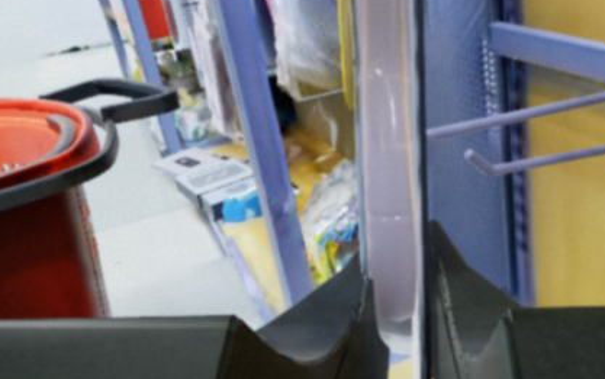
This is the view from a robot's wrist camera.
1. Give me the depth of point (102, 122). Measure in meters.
0.639 meters
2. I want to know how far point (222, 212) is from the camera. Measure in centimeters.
118.7 centimeters
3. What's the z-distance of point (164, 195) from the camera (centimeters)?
151.2 centimeters
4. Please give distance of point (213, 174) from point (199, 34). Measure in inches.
18.3 inches
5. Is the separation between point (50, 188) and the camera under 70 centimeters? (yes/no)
Yes
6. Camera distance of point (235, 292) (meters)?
1.045 meters
